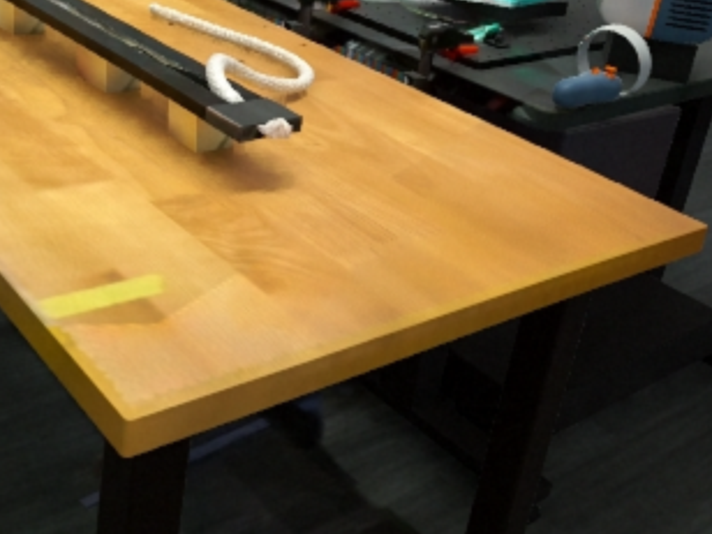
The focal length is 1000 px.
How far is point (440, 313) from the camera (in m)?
0.691
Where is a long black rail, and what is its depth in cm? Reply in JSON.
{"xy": [95, 38], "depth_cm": 99.5}
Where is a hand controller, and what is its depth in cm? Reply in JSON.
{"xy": [611, 89], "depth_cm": 121.3}
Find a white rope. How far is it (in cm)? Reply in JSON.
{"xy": [227, 63], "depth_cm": 94.8}
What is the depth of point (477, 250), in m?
0.791
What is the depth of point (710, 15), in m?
1.322
